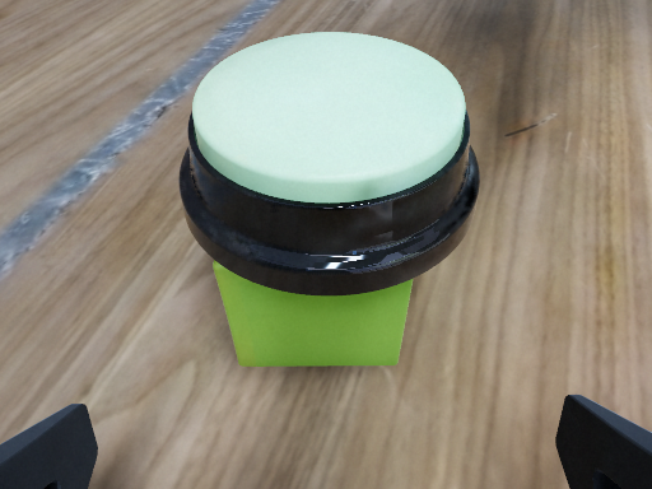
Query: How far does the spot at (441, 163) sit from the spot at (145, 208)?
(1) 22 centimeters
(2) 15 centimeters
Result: 2
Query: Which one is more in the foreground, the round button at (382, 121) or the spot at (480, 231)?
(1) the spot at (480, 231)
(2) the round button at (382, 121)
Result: 2
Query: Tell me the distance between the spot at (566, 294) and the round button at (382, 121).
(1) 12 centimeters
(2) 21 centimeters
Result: 1
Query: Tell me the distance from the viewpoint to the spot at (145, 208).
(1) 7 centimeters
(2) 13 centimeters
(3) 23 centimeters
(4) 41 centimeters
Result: 3
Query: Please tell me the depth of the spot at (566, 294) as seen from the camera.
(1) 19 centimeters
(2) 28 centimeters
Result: 1
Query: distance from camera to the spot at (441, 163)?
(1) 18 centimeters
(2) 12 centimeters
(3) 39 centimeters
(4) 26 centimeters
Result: 2
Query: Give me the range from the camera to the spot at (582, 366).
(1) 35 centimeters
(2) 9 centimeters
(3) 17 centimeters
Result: 3
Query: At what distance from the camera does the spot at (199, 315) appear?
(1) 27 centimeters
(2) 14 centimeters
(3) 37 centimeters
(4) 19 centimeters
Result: 4
